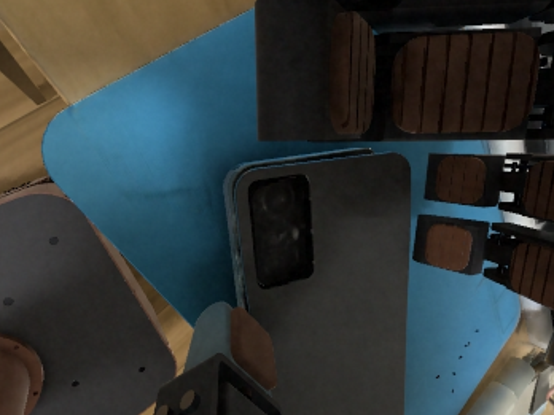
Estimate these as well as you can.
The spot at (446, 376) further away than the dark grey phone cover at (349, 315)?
Yes
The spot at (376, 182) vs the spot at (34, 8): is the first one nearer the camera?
No
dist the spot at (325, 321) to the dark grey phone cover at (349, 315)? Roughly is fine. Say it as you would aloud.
One centimetre
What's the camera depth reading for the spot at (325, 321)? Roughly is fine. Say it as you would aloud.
Thirteen centimetres
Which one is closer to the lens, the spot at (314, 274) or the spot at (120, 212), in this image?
The spot at (120, 212)
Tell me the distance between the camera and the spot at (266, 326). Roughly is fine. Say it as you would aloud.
Twelve centimetres
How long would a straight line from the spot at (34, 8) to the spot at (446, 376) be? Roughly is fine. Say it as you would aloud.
Twenty-nine centimetres
